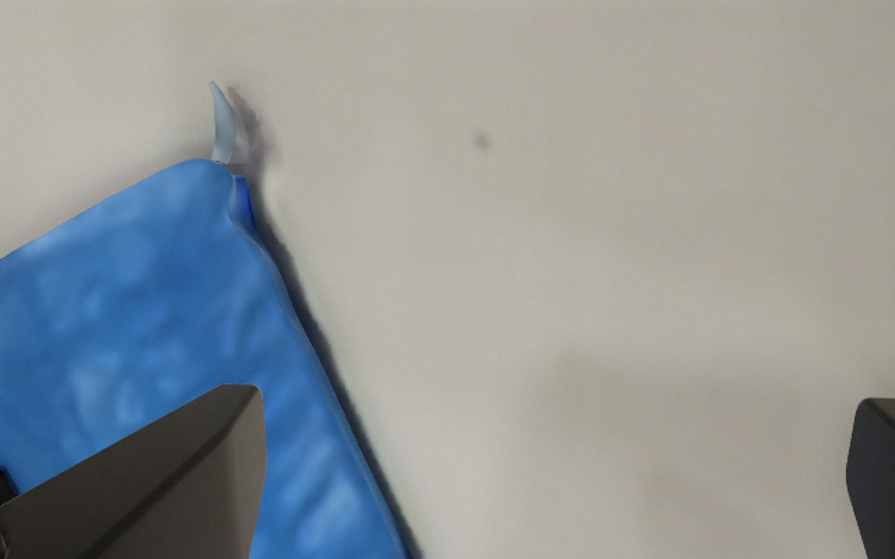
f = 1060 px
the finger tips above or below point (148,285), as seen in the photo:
below
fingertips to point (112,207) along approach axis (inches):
3.5
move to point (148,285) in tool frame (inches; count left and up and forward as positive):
2.7, -0.7, 3.1
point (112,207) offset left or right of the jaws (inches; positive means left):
3.0
